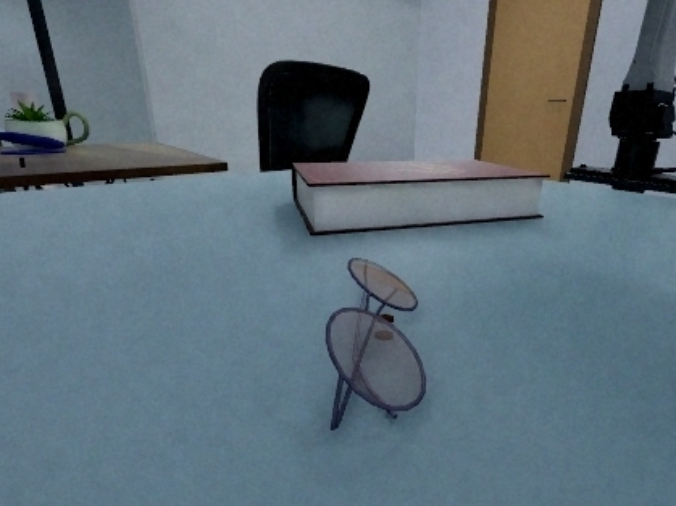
Is the thin framed eyeglasses at (389,373) nearer to the point the photo was taken from than the chair at (334,102)? Answer in JSON. Answer: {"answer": true}
which of point (158,493) and the thick red hardcover book at (423,186) does the camera see from farther away
Answer in JSON. Answer: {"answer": "thick red hardcover book at (423,186)"}
distance from camera to point (149,335)? Use centimetres. Answer in JSON. Answer: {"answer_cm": 20.7}
which one closer to camera, point (267,440) or point (515,340)? Answer in JSON. Answer: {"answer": "point (267,440)"}
Please tell me the depth of point (187,476) as seen from the camera. Use centimetres. Answer in JSON. Answer: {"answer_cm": 12.7}
Between the thin framed eyeglasses at (389,373) and the thick red hardcover book at (423,186), how far is it? Use centimetres. Answer in JSON. Answer: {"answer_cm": 26.2}
